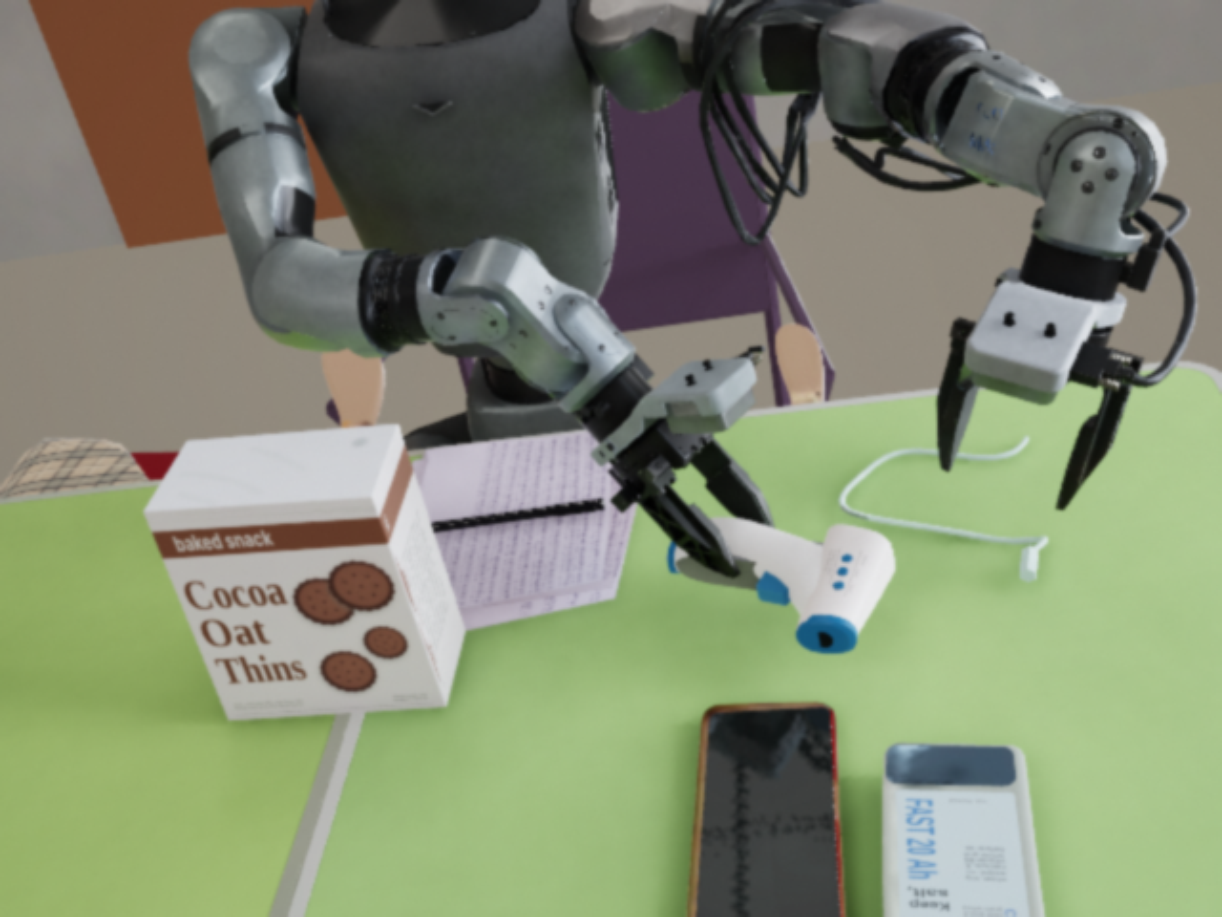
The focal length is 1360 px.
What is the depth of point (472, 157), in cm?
93.4
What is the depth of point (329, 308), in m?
0.85
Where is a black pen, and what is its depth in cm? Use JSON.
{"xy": [598, 505], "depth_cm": 98.1}
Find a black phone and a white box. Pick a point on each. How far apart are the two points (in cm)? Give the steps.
Black phone: pixel (766, 868), depth: about 68.6 cm
White box: pixel (333, 616), depth: about 80.5 cm
Offset in the image plane: about 26.9 cm
Depth offset = 80.5 - 68.6 = 11.9 cm
Total distance = sqrt(offset in the image plane^2 + depth offset^2) = sqrt(26.9^2 + 11.9^2) = 29.4 cm
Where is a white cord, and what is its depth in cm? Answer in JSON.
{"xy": [1026, 568], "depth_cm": 83.3}
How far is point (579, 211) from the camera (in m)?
0.99
